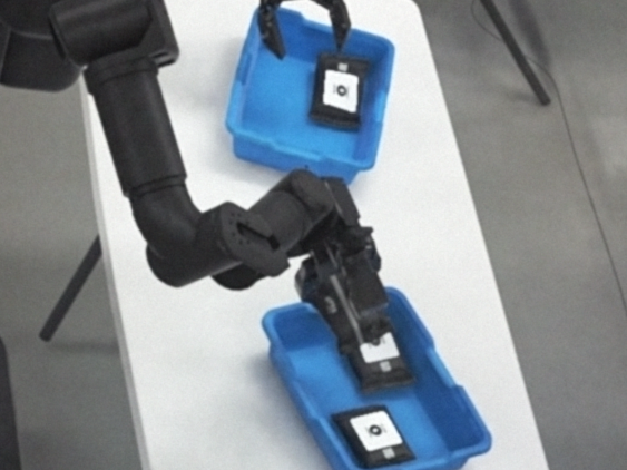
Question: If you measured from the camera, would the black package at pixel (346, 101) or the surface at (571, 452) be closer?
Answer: the black package at pixel (346, 101)

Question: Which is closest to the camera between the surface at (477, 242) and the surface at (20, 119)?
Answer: the surface at (477, 242)

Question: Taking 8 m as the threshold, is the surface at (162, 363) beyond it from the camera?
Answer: no

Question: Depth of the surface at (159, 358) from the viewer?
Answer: 3.99 m

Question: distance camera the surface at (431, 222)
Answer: 4.33 m

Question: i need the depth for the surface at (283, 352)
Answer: 3.95 m

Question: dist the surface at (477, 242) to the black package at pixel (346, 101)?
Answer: 0.32 m

